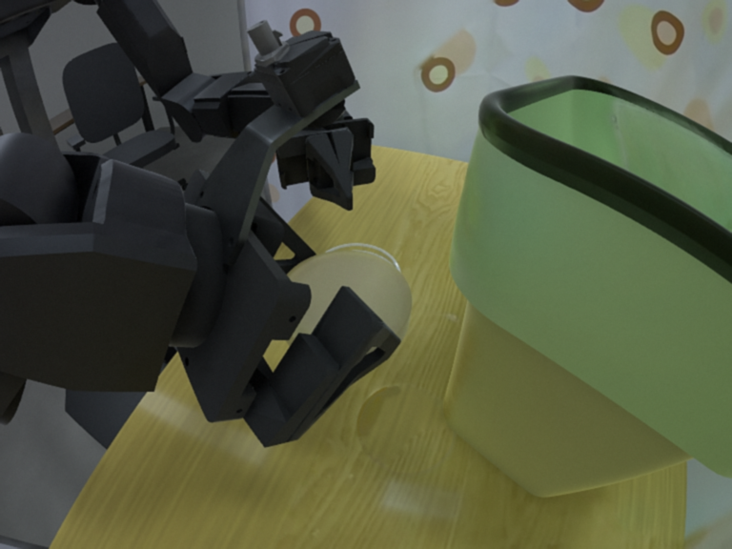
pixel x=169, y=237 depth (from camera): 8.2 centimetres.
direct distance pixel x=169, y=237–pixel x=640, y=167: 31.5 centimetres.
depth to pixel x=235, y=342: 10.1 centimetres.
